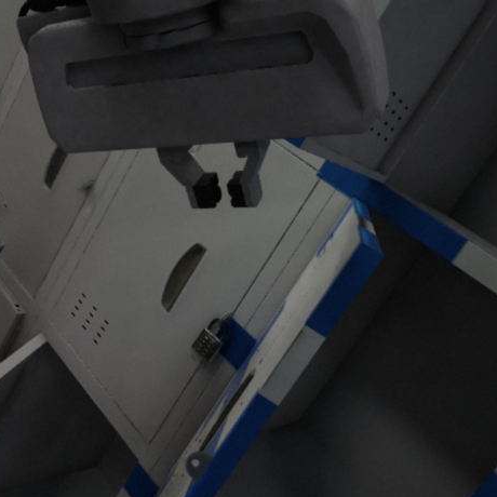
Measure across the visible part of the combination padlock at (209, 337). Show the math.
Physical size: about 3.6 cm
Edge pixels: (201, 331), (222, 346)
Apparent size = sqrt((222 - 201)^2 + (346 - 331)^2) = 26 px
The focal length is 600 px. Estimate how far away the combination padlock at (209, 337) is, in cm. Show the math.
Distance from the camera = focal length * physical size / apparent size = 600 * 3.6 / 26 = 83.1 cm
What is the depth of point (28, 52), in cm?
33.7
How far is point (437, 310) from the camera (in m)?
1.057
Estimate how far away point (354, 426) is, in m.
1.125
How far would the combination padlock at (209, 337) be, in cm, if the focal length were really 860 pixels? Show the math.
Distance from the camera = focal length * physical size / apparent size = 860 * 3.6 / 26 = 119.1 cm
